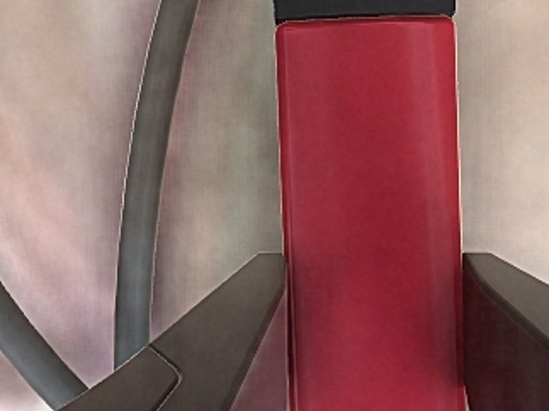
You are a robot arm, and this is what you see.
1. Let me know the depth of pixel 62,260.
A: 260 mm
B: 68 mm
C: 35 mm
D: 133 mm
D: 133 mm
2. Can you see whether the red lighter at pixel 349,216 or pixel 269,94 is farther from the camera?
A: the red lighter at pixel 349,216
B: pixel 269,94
B: pixel 269,94
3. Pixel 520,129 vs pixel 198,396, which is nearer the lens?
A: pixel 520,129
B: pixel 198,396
B: pixel 198,396
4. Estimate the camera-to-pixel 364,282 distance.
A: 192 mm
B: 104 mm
B: 104 mm
